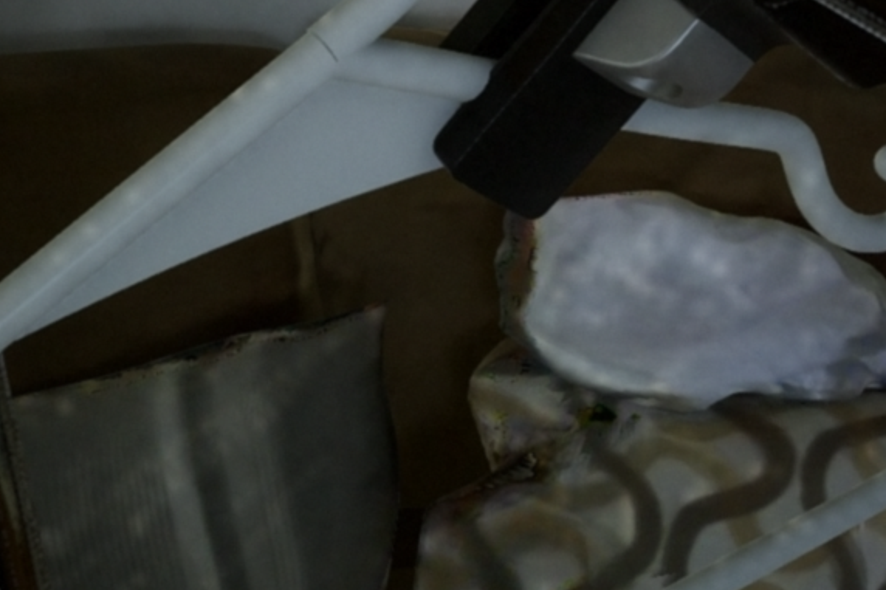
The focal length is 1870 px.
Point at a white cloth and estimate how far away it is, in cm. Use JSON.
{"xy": [707, 333], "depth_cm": 150.6}
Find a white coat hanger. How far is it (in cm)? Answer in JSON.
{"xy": [322, 123], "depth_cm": 24.1}
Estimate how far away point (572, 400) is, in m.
1.517
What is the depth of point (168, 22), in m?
1.841
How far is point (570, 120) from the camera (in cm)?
25.7
